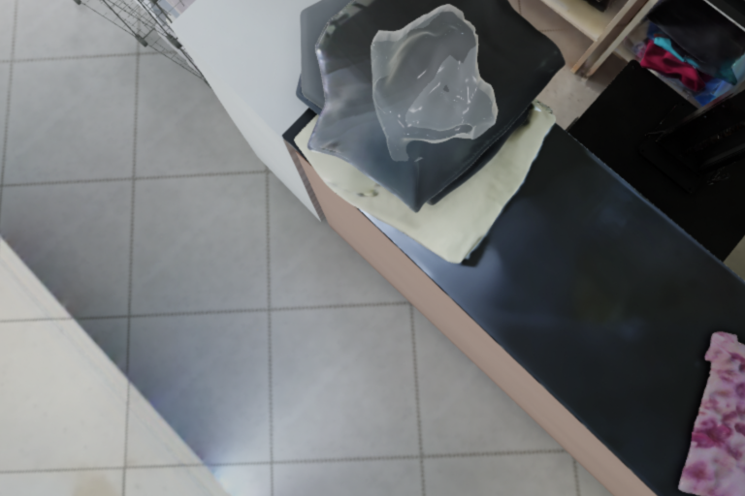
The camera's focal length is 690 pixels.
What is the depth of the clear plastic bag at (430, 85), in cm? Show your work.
Actual size: about 18.9 cm
Edges: (410, 22), (448, 140)
Apparent size = sqrt((448 - 410)^2 + (140 - 22)^2) = 124 px
Depth = focal length * actual size / apparent size = 690 * 18.9 / 124 = 105.2 cm
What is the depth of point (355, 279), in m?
2.093
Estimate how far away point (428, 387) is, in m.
2.005
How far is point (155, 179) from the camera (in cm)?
219.7
